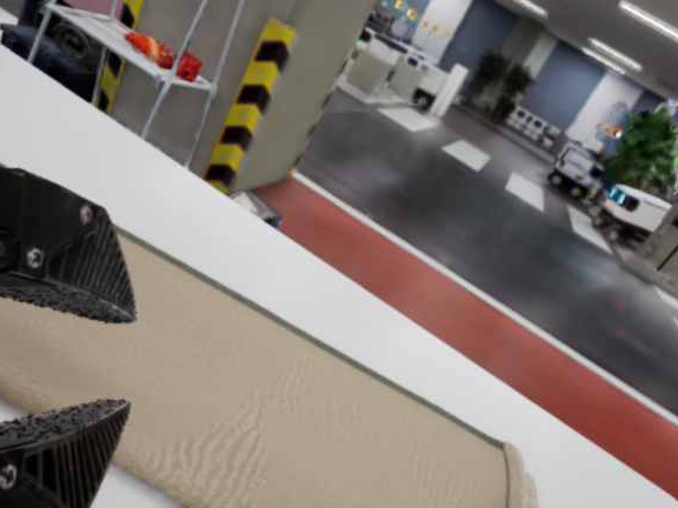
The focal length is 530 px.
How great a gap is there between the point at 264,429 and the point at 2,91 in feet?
1.372

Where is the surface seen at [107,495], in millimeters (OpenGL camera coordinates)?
(-101, -107, -241)

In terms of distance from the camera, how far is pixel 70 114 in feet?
1.753

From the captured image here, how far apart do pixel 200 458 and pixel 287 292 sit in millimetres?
192

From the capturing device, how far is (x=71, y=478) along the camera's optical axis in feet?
0.473

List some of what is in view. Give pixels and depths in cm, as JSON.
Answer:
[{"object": "rack", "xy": [165, 77], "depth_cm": 197.7}]

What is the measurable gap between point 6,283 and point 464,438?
1.081 feet

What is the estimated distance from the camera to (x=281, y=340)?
0.383 meters

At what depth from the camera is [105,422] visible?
0.164m

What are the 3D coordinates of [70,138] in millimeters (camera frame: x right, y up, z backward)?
(-241, 104, -495)

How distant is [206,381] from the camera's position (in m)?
0.319

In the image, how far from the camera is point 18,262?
0.407 ft

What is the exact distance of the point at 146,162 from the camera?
1.722ft

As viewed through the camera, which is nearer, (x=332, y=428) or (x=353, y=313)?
(x=332, y=428)

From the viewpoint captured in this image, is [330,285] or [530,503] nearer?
[530,503]

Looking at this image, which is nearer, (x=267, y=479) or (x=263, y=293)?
(x=267, y=479)

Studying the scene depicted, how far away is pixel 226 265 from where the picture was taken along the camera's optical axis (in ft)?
1.443

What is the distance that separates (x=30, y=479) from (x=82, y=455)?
0.91 inches
